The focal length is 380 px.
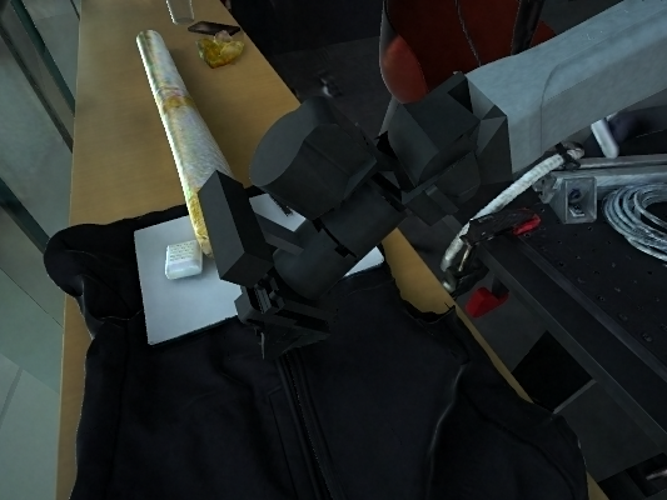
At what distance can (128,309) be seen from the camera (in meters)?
0.455

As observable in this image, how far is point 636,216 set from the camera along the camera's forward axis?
452 mm

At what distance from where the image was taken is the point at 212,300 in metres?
0.454

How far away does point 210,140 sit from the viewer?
591 mm

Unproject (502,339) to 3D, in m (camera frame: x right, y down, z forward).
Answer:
(0.558, 0.295, 1.264)

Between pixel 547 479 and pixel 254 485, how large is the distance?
239mm

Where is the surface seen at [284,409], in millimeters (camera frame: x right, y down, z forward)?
(-47, 154, 364)

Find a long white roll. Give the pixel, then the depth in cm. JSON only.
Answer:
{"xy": [167, 86], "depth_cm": 73.3}

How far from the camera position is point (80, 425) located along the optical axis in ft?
1.083

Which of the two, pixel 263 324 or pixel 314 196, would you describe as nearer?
pixel 314 196

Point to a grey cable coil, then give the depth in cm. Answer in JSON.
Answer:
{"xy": [648, 236], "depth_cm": 44.9}

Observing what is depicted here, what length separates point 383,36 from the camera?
1392 mm

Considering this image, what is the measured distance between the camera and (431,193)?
0.808 feet

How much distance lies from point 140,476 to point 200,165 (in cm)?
37.8

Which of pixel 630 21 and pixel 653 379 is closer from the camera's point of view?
pixel 630 21

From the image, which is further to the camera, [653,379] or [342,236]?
[653,379]

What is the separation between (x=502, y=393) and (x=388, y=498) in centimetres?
16.7

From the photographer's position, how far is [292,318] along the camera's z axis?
0.308 m

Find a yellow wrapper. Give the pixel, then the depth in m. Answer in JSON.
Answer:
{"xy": [222, 56], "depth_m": 0.956}

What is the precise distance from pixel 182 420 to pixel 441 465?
0.239 metres
